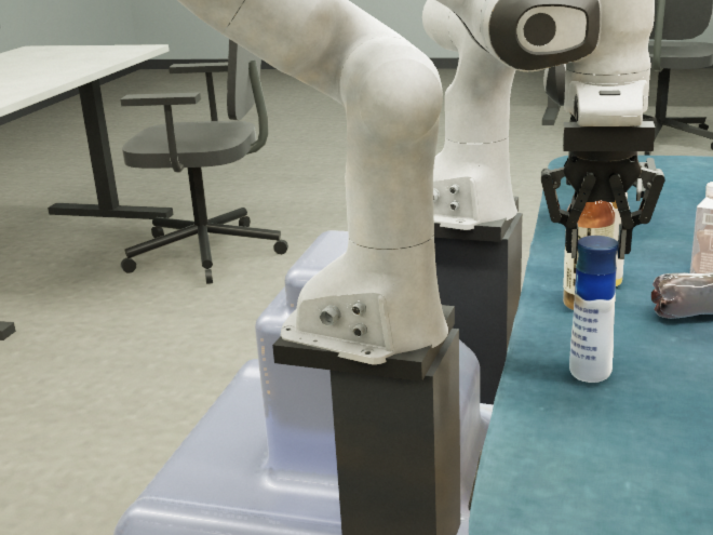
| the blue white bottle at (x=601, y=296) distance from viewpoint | 42.8 in. |
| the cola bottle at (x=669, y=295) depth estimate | 49.6 in. |
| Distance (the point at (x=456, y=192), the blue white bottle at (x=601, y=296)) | 22.2 in. |
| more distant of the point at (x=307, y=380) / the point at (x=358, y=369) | The point at (x=307, y=380). |
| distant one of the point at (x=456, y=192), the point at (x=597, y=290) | The point at (x=456, y=192). |
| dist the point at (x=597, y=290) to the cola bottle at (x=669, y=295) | 8.8 in. |
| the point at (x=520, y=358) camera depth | 47.5 in. |
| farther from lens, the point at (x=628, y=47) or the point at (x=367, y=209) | The point at (x=367, y=209). |
